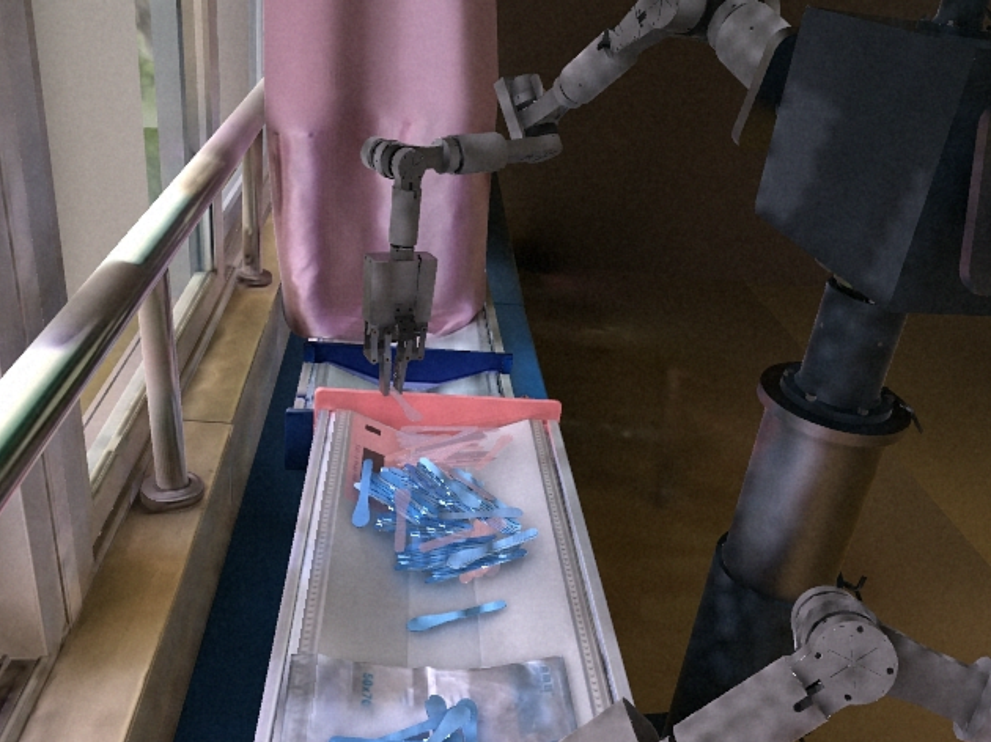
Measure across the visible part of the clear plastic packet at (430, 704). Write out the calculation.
Actual size ≈ 28.7 cm
Edge pixels: (284, 704), (572, 704)
Apparent size = 572 − 284 = 288 px
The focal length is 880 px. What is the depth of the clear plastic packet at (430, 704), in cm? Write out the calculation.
Depth = focal length × actual size ÷ apparent size = 880 × 28.7 ÷ 288 = 87.7 cm
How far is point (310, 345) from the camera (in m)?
1.562
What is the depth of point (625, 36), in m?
1.148
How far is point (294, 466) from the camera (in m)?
1.411
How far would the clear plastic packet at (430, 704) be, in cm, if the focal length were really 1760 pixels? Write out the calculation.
Depth = focal length × actual size ÷ apparent size = 1760 × 28.7 ÷ 288 = 175.4 cm
